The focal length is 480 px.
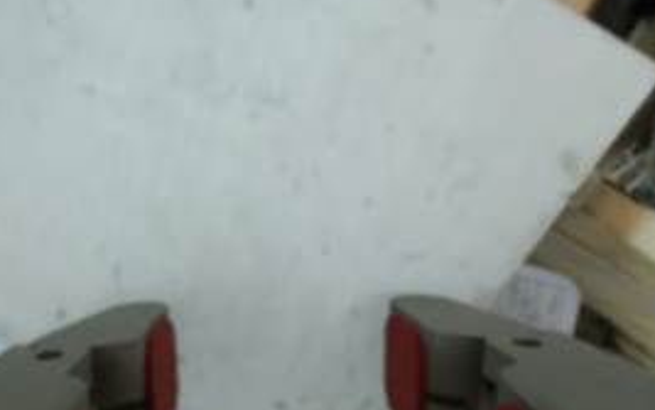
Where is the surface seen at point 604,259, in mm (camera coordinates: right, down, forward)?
(116, 26, 224)

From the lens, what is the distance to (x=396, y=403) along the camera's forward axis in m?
0.14

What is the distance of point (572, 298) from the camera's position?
0.28m

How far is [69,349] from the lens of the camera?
0.313ft

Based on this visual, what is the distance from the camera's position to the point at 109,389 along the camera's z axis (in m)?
0.10

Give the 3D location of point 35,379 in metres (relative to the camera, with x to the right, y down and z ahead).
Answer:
(-0.054, 0.032, 0.078)

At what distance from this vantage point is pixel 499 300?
305 mm

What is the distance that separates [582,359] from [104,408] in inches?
4.10

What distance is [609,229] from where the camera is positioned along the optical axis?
191mm

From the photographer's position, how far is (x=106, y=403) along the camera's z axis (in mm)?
103

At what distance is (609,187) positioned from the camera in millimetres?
190

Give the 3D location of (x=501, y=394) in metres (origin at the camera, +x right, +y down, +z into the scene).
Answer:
(0.030, 0.035, 0.087)

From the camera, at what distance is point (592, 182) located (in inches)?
7.50
